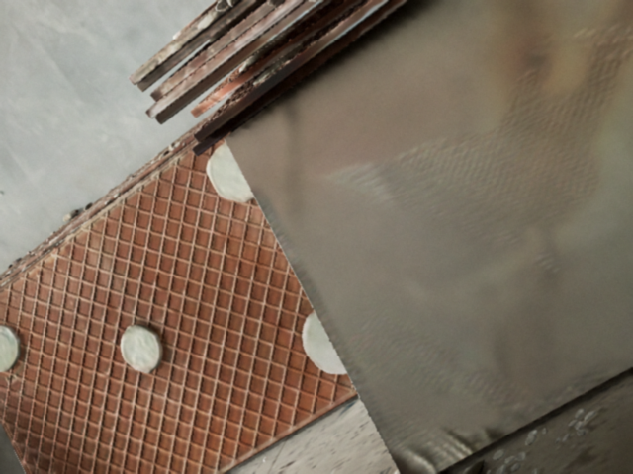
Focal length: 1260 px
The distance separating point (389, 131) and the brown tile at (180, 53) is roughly 145 mm.
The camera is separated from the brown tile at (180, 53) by 792 mm.
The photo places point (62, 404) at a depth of 1127 mm.
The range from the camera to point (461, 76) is 727 mm.
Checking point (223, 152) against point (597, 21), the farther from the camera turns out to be point (223, 152).
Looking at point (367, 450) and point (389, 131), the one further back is point (367, 450).
